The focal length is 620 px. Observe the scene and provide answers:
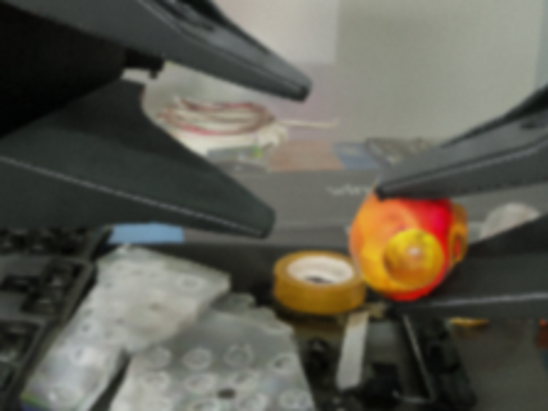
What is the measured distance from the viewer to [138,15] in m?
0.130

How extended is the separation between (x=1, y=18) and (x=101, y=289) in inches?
7.92

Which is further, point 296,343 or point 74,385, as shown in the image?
point 296,343

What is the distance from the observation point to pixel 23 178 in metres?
0.149

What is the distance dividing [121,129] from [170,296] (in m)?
0.149

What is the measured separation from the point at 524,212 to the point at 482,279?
26.2 cm

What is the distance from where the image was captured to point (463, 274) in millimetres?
115

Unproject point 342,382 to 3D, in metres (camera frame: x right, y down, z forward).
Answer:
(0.028, 0.076, 0.259)

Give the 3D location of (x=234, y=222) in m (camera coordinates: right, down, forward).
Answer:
(-0.009, 0.004, 0.145)

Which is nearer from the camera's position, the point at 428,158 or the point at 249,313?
the point at 428,158

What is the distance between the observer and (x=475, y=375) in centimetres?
26.8

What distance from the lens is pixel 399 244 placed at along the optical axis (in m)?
0.097

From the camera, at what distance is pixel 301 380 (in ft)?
0.857

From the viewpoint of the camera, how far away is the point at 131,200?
14.6cm

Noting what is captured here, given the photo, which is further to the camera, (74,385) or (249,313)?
(249,313)

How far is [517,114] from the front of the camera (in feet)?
0.406

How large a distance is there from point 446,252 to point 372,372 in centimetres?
17.0

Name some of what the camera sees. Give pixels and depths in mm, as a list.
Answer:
- brown tape roll (298, 264): 354 mm
- white rubber dome sheet (136, 318): 293 mm
